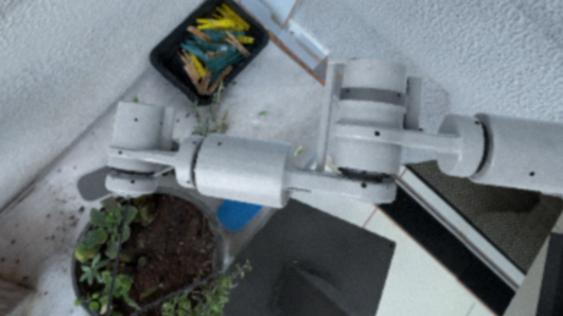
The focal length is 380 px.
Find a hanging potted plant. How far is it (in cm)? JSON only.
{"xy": [179, 269], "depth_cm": 68.8}
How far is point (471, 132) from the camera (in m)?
0.363
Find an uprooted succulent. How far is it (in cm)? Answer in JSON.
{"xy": [194, 133], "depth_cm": 77.6}
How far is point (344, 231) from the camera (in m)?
1.366
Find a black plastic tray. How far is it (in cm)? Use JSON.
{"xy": [171, 59], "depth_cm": 85.3}
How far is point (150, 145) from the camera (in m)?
0.434
